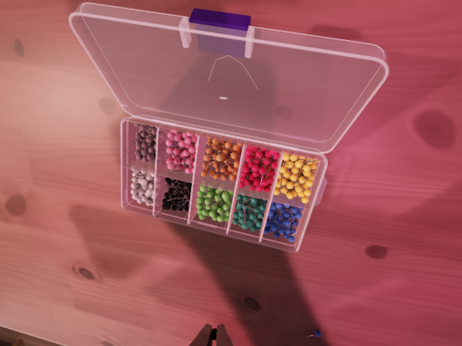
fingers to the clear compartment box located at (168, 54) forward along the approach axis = 4.7 cm.
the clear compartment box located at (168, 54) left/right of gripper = Left.
